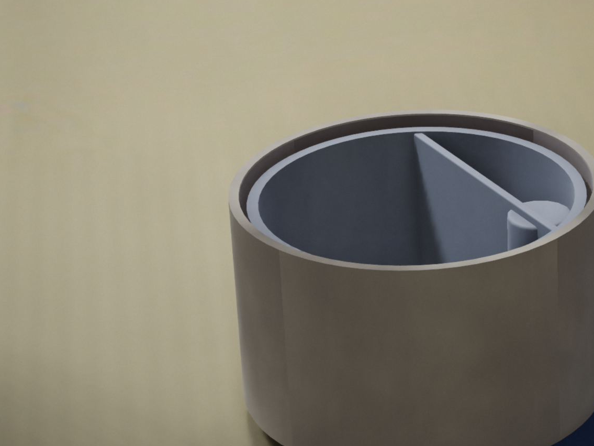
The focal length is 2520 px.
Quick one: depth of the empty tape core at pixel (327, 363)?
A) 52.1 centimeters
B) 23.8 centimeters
A
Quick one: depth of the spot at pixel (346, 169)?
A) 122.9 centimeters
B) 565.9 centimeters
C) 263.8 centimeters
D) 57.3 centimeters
D
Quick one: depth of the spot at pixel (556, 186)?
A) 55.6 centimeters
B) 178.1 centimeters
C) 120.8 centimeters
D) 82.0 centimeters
A
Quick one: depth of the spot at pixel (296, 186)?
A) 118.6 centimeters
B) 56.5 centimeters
B
